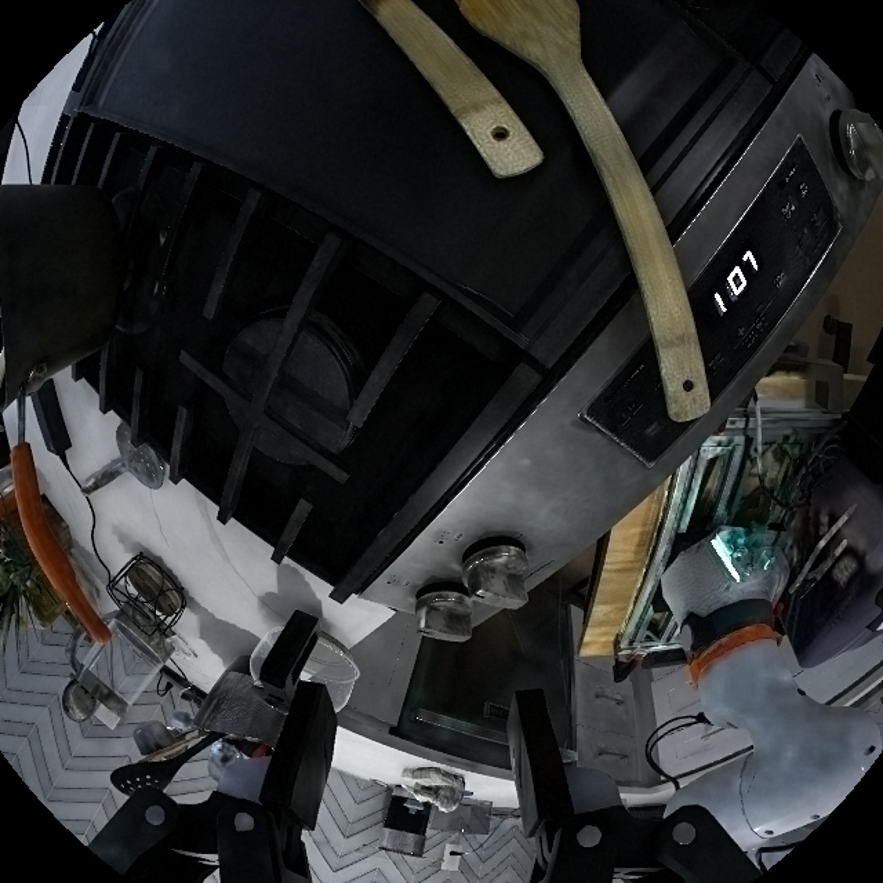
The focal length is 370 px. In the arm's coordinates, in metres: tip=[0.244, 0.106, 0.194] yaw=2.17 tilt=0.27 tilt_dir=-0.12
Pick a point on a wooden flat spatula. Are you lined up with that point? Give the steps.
Wooden flat spatula: at (534, 37)
Spot straight below the gripper: (476, 456)
Offset right in the picture ~ 0.026 m
Offset up in the picture ~ 0.227 m
Picture right, in the arm's axes = (cos(yaw), sin(yaw)) = (cos(2.17), sin(2.17)) = (-0.564, 0.826)
Picture up, in the arm's axes = (-sin(yaw), cos(yaw)) = (-0.826, -0.564)
Move = offset right * picture right + offset up * picture up = 0.026 * (-0.564, 0.826) + 0.227 * (-0.826, -0.564) = (-0.202, -0.107) m
Target = tip + move = (0.244, 0.106) + (-0.202, -0.107) = (0.042, -0.001) m
Length of the move = sqrt((-0.202)**2 + (-0.107)**2) = 0.229 m
Lined up (within 0.02 m)? 0.229 >= 0.02, so no
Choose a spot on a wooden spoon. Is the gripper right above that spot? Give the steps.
Wooden spoon: at (494, 117)
Spot straight below the gripper: (476, 456)
Offset right in the picture ~ 0.006 m
Offset up in the picture ~ 0.175 m
Picture right, in the arm's axes = (cos(yaw), sin(yaw)) = (cos(2.17), sin(2.17)) = (-0.564, 0.826)
Picture up, in the arm's axes = (-sin(yaw), cos(yaw)) = (-0.826, -0.564)
Move = offset right * picture right + offset up * picture up = 0.006 * (-0.564, 0.826) + 0.175 * (-0.826, -0.564) = (-0.148, -0.094) m
Target = tip + move = (0.244, 0.106) + (-0.148, -0.094) = (0.096, 0.012) m
Length of the move = sqrt((-0.148)**2 + (-0.094)**2) = 0.175 m
Lined up (within 0.02 m)? 0.175 >= 0.02, so no
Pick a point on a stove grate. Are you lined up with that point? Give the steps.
Stove grate: at (308, 293)
Spot straight below the gripper: (476, 456)
Offset right in the picture ~ -0.092 m
Offset up in the picture ~ 0.089 m
Picture right, in the arm's axes = (cos(yaw), sin(yaw)) = (cos(2.17), sin(2.17)) = (-0.564, 0.826)
Picture up, in the arm's axes = (-sin(yaw), cos(yaw)) = (-0.826, -0.564)
Move = offset right * picture right + offset up * picture up = -0.092 * (-0.564, 0.826) + 0.089 * (-0.826, -0.564) = (-0.022, -0.126) m
Target = tip + move = (0.244, 0.106) + (-0.022, -0.126) = (0.222, -0.020) m
Length of the move = sqrt((-0.022)**2 + (-0.126)**2) = 0.128 m
Lined up (within 0.02 m)? 0.128 >= 0.02, so no
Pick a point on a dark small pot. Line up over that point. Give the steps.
Dark small pot: at (40, 323)
Spot straight below the gripper: (476, 456)
Offset right in the picture ~ -0.257 m
Offset up in the picture ~ 0.109 m
Picture right, in the arm's axes = (cos(yaw), sin(yaw)) = (cos(2.17), sin(2.17)) = (-0.564, 0.826)
Picture up, in the arm's axes = (-sin(yaw), cos(yaw)) = (-0.826, -0.564)
Move = offset right * picture right + offset up * picture up = -0.257 * (-0.564, 0.826) + 0.109 * (-0.826, -0.564) = (0.055, -0.274) m
Target = tip + move = (0.244, 0.106) + (0.055, -0.274) = (0.299, -0.168) m
Length of the move = sqrt(0.055**2 + (-0.274)**2) = 0.279 m
Already lined up (within 0.02 m)? 0.279 >= 0.02, so no
